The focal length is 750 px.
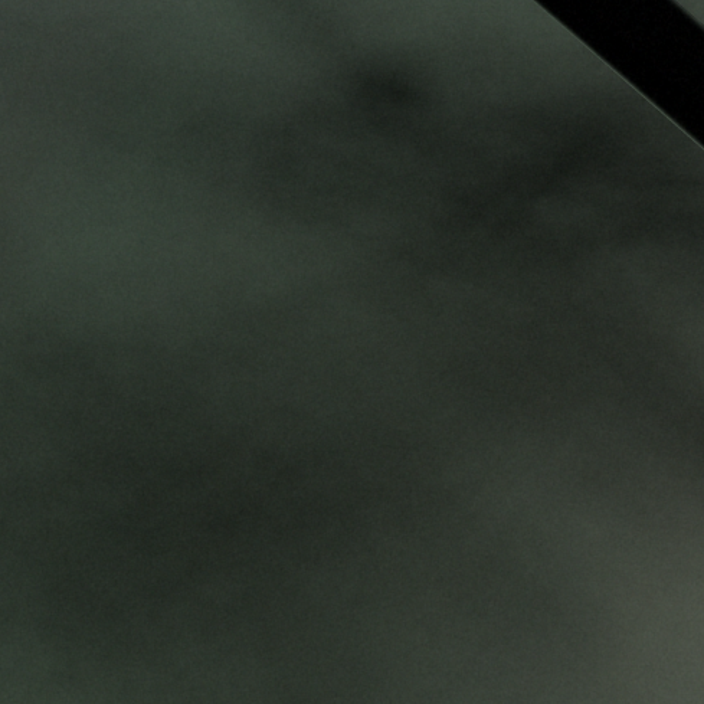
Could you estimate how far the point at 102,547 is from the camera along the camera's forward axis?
144 millimetres

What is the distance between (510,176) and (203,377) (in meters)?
0.075

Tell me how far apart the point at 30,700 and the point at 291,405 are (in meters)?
0.067

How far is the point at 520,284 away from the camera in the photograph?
0.502 feet

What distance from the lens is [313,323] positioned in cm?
15.0

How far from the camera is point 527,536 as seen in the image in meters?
0.149

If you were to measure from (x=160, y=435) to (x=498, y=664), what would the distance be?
0.073 metres

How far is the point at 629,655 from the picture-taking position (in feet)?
0.486

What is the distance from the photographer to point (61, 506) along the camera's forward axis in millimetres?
144

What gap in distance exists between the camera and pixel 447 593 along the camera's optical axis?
0.147 m

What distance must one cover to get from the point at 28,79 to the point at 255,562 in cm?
10.8

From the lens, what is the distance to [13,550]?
143 millimetres

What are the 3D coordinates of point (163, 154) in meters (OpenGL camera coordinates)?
(-0.040, 0.042, -0.151)

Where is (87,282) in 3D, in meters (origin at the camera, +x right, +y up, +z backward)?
(-0.053, 0.014, -0.148)

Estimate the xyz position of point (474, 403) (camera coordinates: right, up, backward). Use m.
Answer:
(0.023, -0.009, -0.150)

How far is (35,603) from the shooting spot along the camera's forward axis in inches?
5.60

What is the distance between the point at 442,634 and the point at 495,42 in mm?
118
